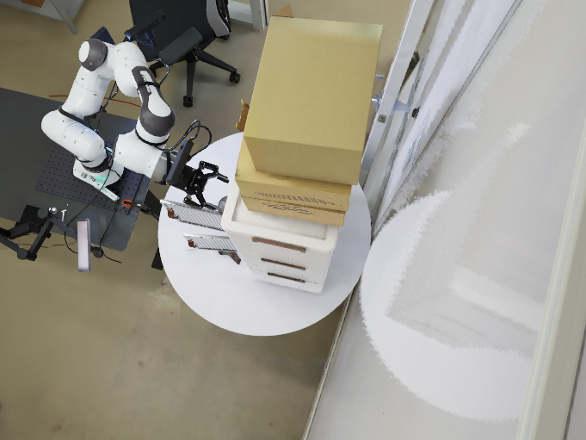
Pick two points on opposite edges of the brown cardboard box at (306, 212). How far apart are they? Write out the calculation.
True size ≈ 24.5 cm
Edges: (243, 201), (344, 219)
Apparent size = sqrt((344 - 243)^2 + (219 - 201)^2) = 103 px
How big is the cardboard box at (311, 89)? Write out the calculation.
True size ≈ 30.0 cm
Edges: (297, 177), (323, 19)
Apparent size = sqrt((323 - 297)^2 + (177 - 19)^2) = 160 px
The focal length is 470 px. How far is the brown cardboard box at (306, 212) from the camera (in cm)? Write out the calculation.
Distance = focal length * true size / apparent size = 470 * 24.5 / 103 = 111.8 cm
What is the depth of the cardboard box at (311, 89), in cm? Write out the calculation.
Distance = focal length * true size / apparent size = 470 * 30.0 / 160 = 88.1 cm
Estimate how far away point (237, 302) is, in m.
1.961
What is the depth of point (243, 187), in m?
1.040
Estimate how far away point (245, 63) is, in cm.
307.6
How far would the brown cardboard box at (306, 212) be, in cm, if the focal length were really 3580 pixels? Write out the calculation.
Distance = focal length * true size / apparent size = 3580 * 24.5 / 103 = 851.6 cm
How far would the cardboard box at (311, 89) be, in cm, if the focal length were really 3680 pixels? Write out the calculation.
Distance = focal length * true size / apparent size = 3680 * 30.0 / 160 = 690.0 cm
